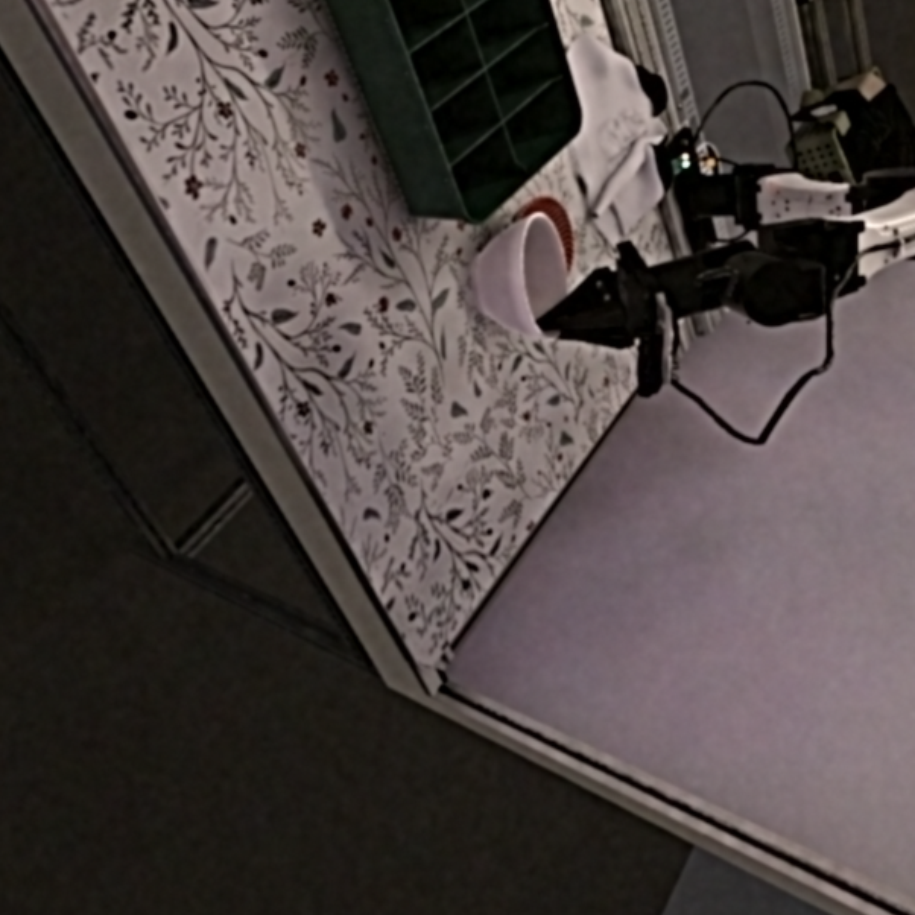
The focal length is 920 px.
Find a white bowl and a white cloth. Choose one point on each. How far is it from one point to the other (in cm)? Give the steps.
White bowl: pixel (529, 253), depth ≈ 90.3 cm
White cloth: pixel (625, 122), depth ≈ 123.6 cm
Gap across the image ≈ 29.4 cm
Depth gap = 123.6 - 90.3 = 33.3 cm
Distance = √(gap across the image² + depth gap²) = √(29.4² + 33.3²) = 44.4 cm
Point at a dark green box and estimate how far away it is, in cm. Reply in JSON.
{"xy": [496, 69], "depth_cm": 104.7}
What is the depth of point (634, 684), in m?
1.013
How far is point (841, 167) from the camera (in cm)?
151.5
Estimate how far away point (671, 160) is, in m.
1.253
